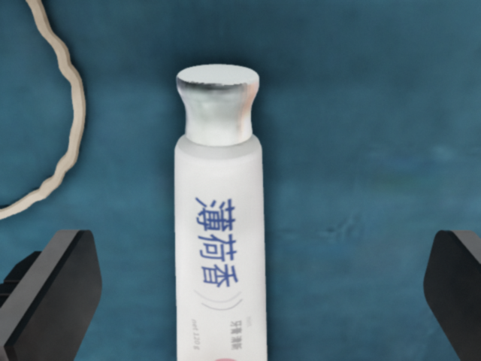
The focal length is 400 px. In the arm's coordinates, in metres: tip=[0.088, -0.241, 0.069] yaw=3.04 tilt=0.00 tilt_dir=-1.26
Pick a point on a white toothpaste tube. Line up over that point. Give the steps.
White toothpaste tube: at (211, 290)
Going straight down, the gripper lands at: (256, 170)
Gap right in the picture ≈ -0.018 m
Gap up in the picture ≈ -0.059 m
Picture right, in the arm's axes = (cos(yaw), sin(yaw)) = (cos(3.04), sin(3.04)) = (-0.995, 0.101)
Picture up, in the arm's axes = (-sin(yaw), cos(yaw)) = (-0.101, -0.995)
Move = gap right * picture right + gap up * picture up = -0.018 * (-0.995, 0.101) + (-0.059) * (-0.101, -0.995) = (0.024, 0.057) m
New position = tip + move = (0.088, -0.241) + (0.024, 0.057) = (0.112, -0.184) m
Distance to move = sqrt(0.024^2 + 0.057^2) = 0.062 m
Lined up before moving (within 0.02 m)? 0.062 >= 0.02, so no
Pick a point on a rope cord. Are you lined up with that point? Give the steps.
Rope cord: at (10, 210)
Going straight down, the gripper lands at: (256, 170)
Gap right in the picture ≈ -0.112 m
Gap up in the picture ≈ -0.029 m
Picture right, in the arm's axes = (cos(yaw), sin(yaw)) = (cos(3.04), sin(3.04)) = (-0.995, 0.101)
Picture up, in the arm's axes = (-sin(yaw), cos(yaw)) = (-0.101, -0.995)
Move = gap right * picture right + gap up * picture up = -0.112 * (-0.995, 0.101) + (-0.029) * (-0.101, -0.995) = (0.114, 0.018) m
New position = tip + move = (0.088, -0.241) + (0.114, 0.018) = (0.202, -0.223) m
Distance to move = sqrt(0.114^2 + 0.018^2) = 0.115 m
Lined up (within 0.02 m)? 0.115 >= 0.02, so no
